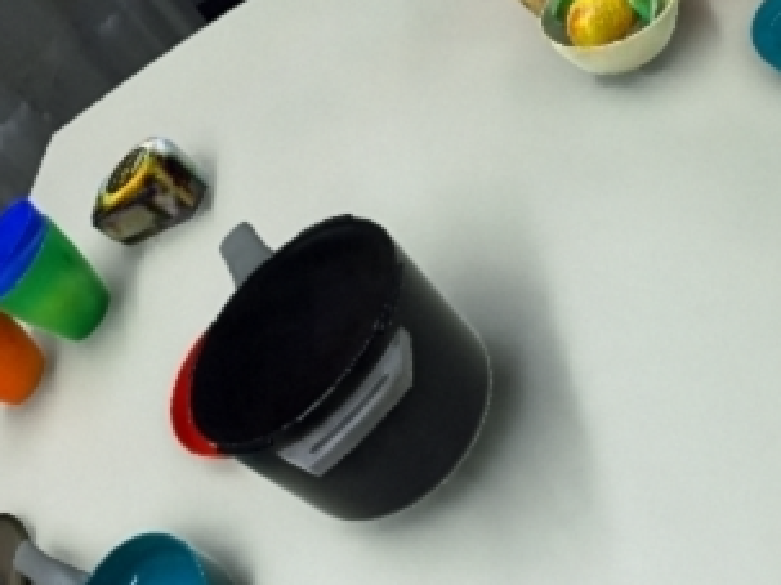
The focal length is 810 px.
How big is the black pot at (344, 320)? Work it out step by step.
Actual size ≈ 10.3 cm
Opposite edges: (268, 480), (401, 249)
Size in the image = √((401 − 268)² + (480 − 249)²) = 267 px
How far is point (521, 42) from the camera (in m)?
0.50
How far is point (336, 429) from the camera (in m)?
0.28
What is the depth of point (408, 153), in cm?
49.0
